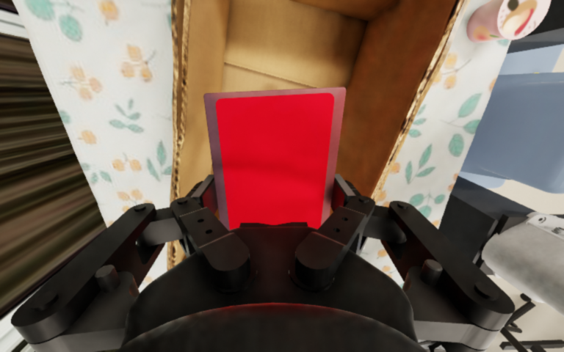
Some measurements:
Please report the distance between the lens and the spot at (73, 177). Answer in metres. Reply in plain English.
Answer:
The depth is 0.535 metres.
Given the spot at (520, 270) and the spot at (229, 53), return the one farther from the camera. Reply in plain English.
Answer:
the spot at (520, 270)
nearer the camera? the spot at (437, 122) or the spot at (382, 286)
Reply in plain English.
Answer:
The spot at (382, 286) is the nearer one.
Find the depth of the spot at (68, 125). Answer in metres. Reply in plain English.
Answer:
0.328 metres or so.
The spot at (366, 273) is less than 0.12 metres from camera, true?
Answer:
yes
